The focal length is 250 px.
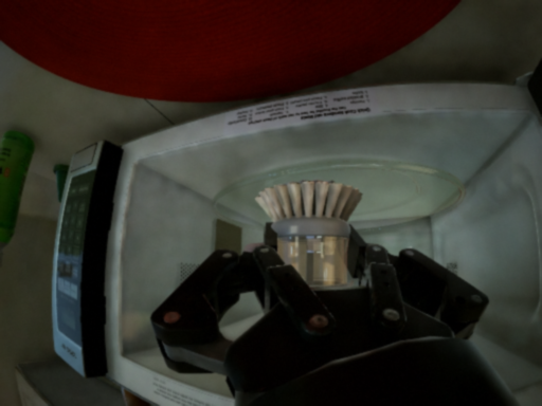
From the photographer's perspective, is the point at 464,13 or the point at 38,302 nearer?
the point at 464,13

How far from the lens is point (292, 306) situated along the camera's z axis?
0.256 feet

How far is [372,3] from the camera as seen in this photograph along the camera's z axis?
0.383ft

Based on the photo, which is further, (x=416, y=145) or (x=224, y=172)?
(x=224, y=172)

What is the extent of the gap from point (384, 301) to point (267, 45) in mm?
182

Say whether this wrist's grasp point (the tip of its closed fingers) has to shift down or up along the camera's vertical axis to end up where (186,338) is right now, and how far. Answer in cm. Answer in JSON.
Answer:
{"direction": "down", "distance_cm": 2.2}

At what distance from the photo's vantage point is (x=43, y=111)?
207 mm

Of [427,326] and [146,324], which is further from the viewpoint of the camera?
[146,324]

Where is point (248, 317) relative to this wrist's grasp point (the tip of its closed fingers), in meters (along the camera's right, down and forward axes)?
(-0.073, 0.218, 0.311)

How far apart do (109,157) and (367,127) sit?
0.268 metres

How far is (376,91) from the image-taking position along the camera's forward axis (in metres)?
0.170

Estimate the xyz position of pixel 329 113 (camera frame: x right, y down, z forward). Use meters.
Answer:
(0.045, -0.068, 0.179)

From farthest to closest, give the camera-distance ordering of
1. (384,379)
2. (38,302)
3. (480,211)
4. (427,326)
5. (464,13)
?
1. (38,302)
2. (480,211)
3. (464,13)
4. (427,326)
5. (384,379)

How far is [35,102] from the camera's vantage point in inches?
7.33

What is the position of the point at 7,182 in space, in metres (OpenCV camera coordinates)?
(-0.377, -0.030, 0.213)

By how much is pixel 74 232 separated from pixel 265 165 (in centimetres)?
23.0

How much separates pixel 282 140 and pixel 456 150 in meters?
0.181

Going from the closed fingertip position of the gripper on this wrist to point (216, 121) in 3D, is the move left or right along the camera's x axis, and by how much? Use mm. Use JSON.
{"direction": "left", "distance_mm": 76}

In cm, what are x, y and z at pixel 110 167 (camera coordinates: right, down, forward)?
(-18.3, -4.0, 24.2)

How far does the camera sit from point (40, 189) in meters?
0.587

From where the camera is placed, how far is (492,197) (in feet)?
0.702

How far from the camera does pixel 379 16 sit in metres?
0.126

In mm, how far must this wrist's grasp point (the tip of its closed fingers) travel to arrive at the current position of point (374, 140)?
106

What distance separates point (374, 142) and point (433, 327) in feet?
0.565

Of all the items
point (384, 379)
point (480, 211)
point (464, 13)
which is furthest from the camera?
point (480, 211)

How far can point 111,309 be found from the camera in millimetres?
208

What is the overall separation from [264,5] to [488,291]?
396mm
